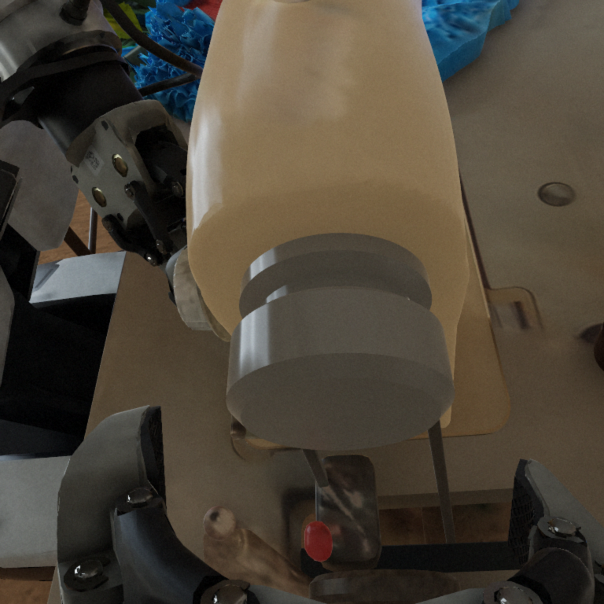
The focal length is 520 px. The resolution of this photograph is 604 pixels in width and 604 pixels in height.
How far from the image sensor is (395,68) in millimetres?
179

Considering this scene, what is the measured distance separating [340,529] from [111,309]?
85.9 cm

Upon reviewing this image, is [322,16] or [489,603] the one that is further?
[322,16]

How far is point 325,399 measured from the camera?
0.15m

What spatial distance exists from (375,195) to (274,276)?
4.1cm

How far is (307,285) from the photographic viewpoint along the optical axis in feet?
0.54

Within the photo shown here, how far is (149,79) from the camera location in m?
0.58

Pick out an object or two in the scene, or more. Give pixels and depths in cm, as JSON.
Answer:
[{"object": "sewing machine hand wheel", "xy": [357, 351], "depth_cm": 14.1}]

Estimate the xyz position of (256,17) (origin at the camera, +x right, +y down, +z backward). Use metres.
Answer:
(-0.017, -0.108, -0.197)

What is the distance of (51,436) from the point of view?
3.432ft

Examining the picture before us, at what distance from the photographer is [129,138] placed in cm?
27.2

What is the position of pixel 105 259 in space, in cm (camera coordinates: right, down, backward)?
(-41.1, -9.0, -109.1)

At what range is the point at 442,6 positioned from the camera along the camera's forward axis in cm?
53.3

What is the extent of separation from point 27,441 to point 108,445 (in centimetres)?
107.3

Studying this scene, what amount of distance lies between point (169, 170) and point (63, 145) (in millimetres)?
67

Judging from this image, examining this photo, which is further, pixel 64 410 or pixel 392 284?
pixel 64 410

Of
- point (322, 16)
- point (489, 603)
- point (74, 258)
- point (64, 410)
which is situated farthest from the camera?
point (74, 258)

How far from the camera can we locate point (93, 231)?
131.1cm
